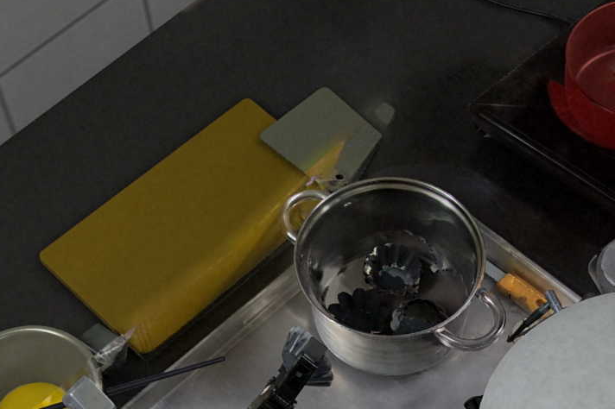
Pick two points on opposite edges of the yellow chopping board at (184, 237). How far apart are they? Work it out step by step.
Real span ≈ 30.5 cm
Edges: (89, 309), (287, 160)
Span in the image = √((287 − 89)² + (309 − 160)²) = 248 px
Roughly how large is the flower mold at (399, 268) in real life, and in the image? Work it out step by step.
Real span ≈ 6.0 cm
Edges: (365, 264), (418, 271)
Span in the image = √((418 − 365)² + (271 − 264)²) = 53 px
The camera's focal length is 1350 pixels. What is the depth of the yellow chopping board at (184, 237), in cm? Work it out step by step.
Depth = focal length × real span / span in the image = 1350 × 30.5 / 248 = 166.0 cm
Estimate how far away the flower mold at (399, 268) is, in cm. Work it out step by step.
Depth = focal length × real span / span in the image = 1350 × 6.0 / 53 = 152.8 cm
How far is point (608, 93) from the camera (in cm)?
158.6
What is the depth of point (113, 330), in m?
1.548
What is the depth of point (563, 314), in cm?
78.1
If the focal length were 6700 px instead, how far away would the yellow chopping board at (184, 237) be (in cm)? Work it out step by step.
Depth = focal length × real span / span in the image = 6700 × 30.5 / 248 = 824.0 cm
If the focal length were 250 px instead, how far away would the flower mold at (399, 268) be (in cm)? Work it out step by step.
Depth = focal length × real span / span in the image = 250 × 6.0 / 53 = 28.3 cm
